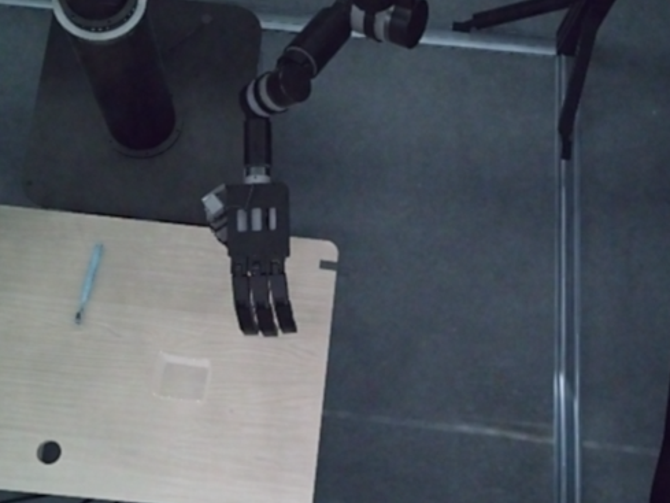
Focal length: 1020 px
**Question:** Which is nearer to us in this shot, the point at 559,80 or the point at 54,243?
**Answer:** The point at 54,243.

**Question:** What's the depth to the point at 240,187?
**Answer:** ~6.0 feet.

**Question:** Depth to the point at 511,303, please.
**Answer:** ~9.5 feet.

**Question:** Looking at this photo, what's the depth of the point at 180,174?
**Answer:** ~8.3 feet.

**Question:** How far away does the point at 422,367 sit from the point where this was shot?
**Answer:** ~9.3 feet.

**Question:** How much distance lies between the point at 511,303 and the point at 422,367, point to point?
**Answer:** ~1.0 feet.

